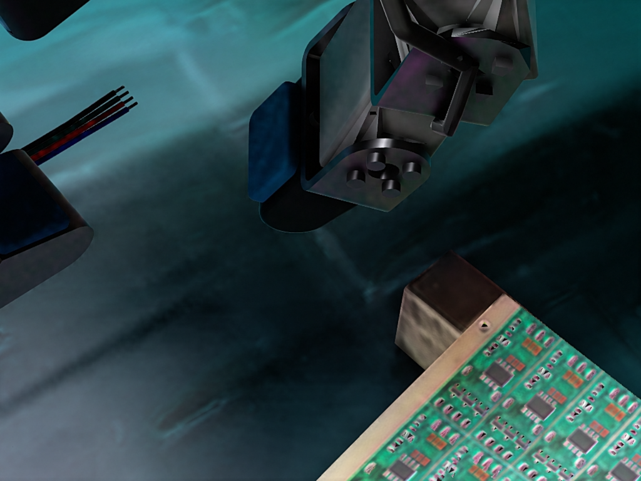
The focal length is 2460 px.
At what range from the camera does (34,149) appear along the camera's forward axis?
541 mm

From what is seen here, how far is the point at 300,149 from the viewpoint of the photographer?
1.645ft

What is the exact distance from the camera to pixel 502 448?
1.770 feet

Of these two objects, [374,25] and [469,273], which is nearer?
[374,25]

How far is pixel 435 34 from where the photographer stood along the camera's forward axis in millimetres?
436

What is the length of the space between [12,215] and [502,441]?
119mm

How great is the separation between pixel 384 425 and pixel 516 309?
0.138 feet

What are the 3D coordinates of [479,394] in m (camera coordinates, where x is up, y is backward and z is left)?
(-0.034, -0.546, -0.035)

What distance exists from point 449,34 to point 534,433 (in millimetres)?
133

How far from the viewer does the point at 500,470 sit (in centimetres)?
53.7

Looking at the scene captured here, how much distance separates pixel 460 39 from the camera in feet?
1.438

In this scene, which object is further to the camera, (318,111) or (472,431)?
(472,431)

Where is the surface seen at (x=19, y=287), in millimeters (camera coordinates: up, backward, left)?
(-10, -521, 64)

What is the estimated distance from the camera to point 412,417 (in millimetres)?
543

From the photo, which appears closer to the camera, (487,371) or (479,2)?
(479,2)

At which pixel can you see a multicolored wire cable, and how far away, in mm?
(47, 141), 542 mm

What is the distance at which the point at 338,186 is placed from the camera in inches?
19.37

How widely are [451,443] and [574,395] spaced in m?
0.030
